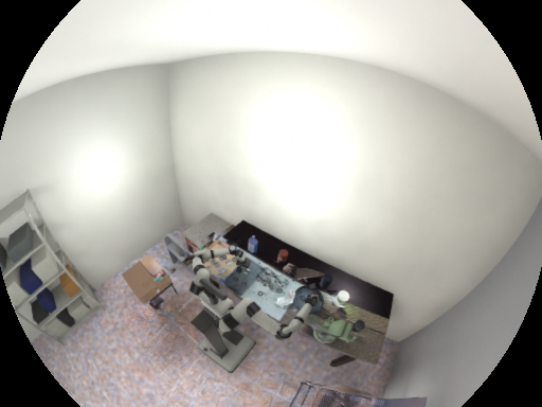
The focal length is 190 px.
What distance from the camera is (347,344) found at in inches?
44.37

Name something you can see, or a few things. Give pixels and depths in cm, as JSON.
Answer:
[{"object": "dark mat", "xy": [239, 290], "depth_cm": 147.1}, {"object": "green bench vice", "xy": [320, 326], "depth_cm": 115.1}, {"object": "large carton", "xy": [144, 289], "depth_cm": 168.6}]

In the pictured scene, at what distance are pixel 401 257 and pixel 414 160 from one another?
84.0cm

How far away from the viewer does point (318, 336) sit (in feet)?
3.833

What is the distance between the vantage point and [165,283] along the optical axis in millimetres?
1913

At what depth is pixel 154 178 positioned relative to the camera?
7.718 ft

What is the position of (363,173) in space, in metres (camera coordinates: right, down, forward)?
(0.670, -0.218, 1.265)

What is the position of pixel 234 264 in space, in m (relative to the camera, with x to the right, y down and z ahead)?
(-0.337, 0.561, 1.684)

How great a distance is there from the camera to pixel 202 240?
2.106 metres

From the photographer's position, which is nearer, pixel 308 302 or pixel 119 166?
pixel 308 302

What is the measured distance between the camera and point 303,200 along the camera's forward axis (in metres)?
1.667

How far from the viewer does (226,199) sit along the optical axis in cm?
225.2

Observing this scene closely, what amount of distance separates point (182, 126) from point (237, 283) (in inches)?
76.09

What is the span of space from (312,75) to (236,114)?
79.2cm

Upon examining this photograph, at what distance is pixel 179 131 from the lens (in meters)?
2.183

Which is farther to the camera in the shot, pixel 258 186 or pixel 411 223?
pixel 258 186

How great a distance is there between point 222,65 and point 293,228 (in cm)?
173.3

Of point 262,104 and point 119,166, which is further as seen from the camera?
point 119,166
